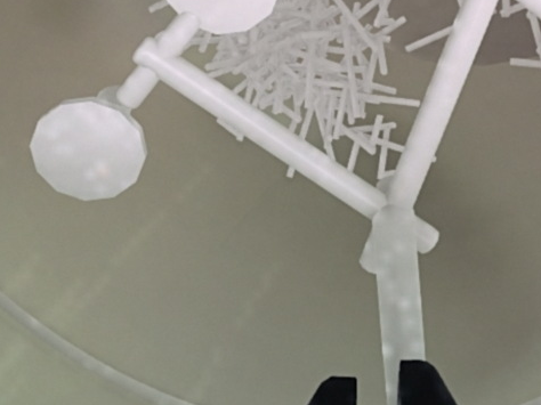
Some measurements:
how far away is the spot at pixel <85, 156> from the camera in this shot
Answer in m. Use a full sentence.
Relative to the camera, the spot at pixel <85, 156> sits at a depth of 0.151 m.
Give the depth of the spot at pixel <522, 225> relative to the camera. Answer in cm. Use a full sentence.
The estimated depth of the spot at pixel <522, 225> from the camera is 80.6 cm.
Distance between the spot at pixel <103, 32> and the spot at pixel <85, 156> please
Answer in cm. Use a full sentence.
The spot at pixel <103, 32> and the spot at pixel <85, 156> sit about 76.8 cm from each other.
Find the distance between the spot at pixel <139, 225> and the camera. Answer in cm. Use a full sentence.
The distance from the camera to the spot at pixel <139, 225> is 83.3 cm.
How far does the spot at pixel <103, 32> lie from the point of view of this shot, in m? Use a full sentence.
The distance from the camera to the spot at pixel <103, 32> is 0.901 m.
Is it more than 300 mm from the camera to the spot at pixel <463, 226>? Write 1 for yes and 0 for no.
1
